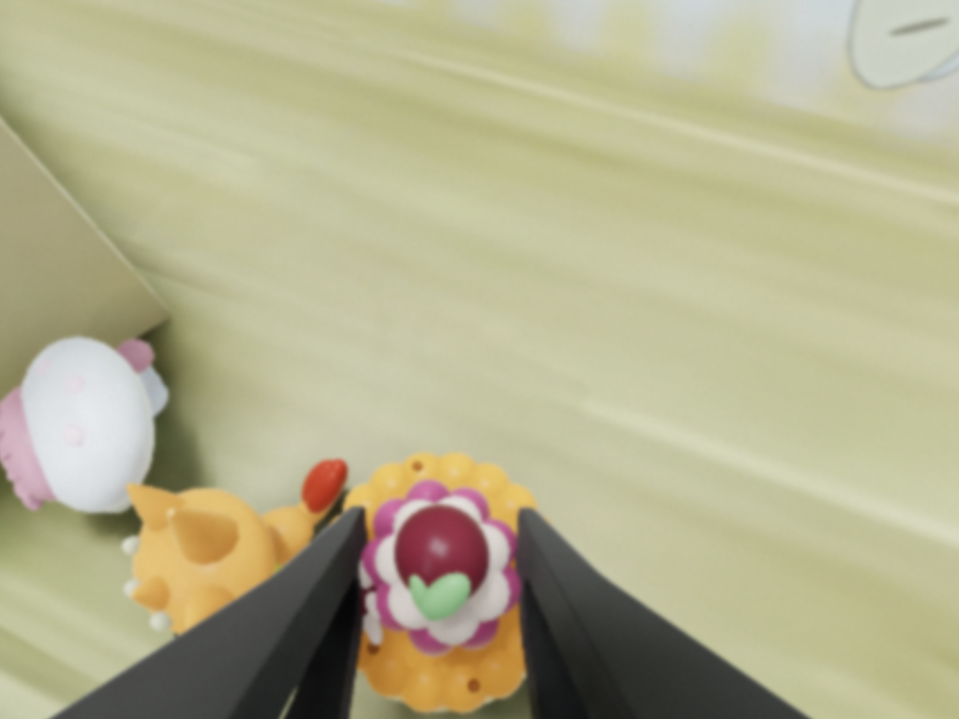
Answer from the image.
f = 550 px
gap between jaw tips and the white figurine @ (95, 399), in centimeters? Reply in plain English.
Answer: The distance from the fingertips to the white figurine @ (95, 399) is 9.1 centimeters.
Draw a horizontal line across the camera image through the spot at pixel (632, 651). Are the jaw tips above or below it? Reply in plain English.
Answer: In the camera image, the jaw tips are above the spot at pixel (632, 651).
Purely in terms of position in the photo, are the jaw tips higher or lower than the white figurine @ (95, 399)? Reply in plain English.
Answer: The jaw tips are lower in the photo.
